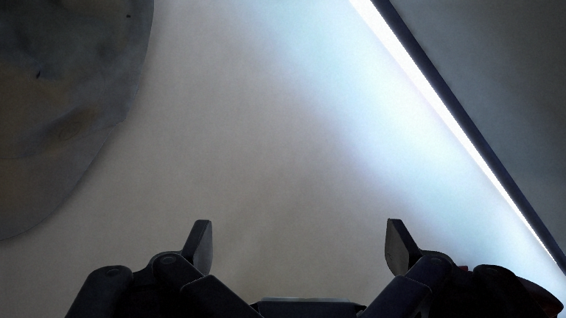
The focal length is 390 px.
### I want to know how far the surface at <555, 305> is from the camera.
About 47.0 centimetres.

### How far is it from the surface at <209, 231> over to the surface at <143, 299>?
I get 5.0 centimetres.

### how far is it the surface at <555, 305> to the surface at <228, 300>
Around 50.8 centimetres, point to point.

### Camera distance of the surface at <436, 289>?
It's 13.3 centimetres away.

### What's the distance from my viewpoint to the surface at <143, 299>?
It's about 14.1 centimetres away.

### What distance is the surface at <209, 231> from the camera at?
The surface at <209, 231> sits about 18.6 centimetres away.

